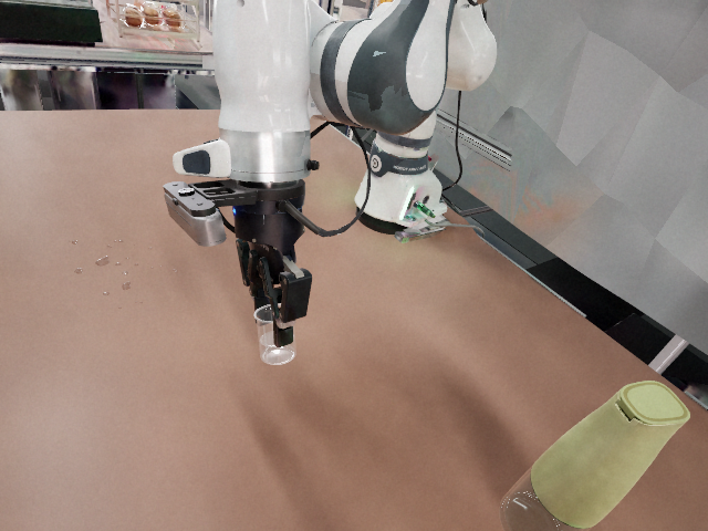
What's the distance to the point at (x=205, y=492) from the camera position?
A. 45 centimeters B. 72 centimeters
A.
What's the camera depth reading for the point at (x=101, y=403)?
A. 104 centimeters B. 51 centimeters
B.
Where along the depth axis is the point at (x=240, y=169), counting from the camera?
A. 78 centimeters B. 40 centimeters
B.
